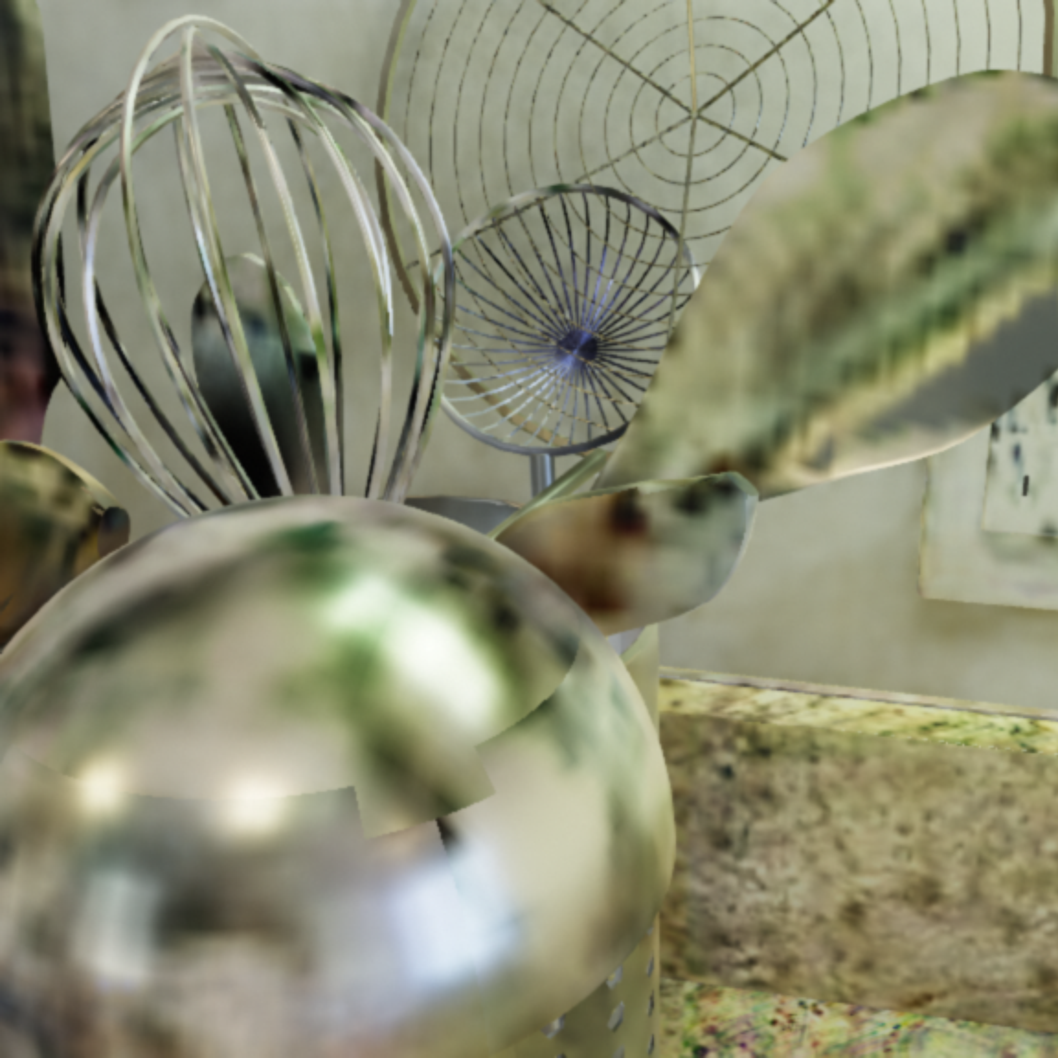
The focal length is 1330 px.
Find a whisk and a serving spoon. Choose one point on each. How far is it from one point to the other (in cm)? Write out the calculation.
Whisk: at (247, 76), depth ≈ 23.0 cm
Serving spoon: at (963, 199), depth ≈ 21.6 cm
Offset across the image ≈ 12.4 cm
Depth offset = 23.0 - 21.6 = 1.4 cm
Straight-line distance = sqrt(offset across the image^2 + depth offset^2) = sqrt(12.4^2 + 1.4^2) = 12.5 cm
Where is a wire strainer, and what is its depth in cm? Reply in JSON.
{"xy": [574, 340], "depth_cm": 33.7}
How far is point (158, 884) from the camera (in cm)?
12.5
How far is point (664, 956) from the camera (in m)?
0.431
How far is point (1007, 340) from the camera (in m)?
0.214
